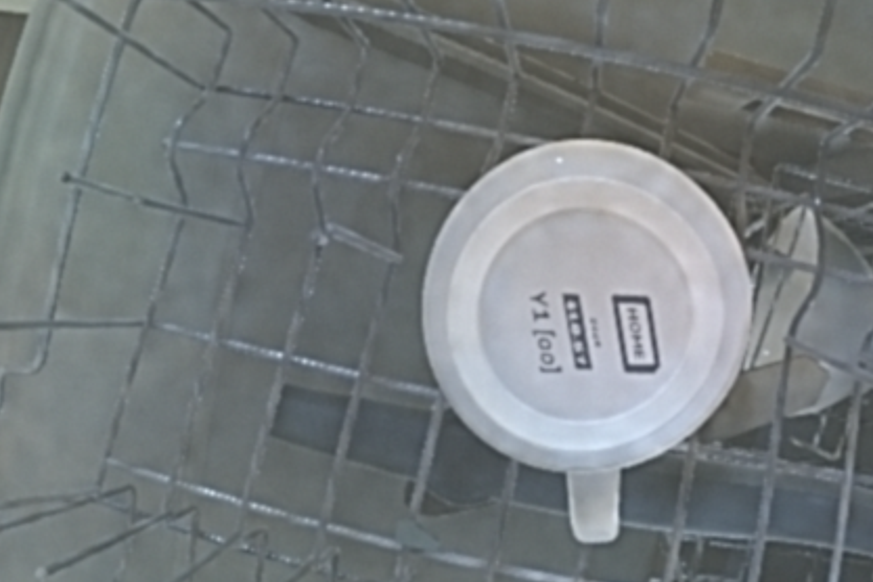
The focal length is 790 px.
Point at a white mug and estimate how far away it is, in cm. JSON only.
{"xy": [526, 338], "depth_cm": 19.7}
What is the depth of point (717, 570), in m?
0.662
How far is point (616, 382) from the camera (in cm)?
19.7
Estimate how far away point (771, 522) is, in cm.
32.8
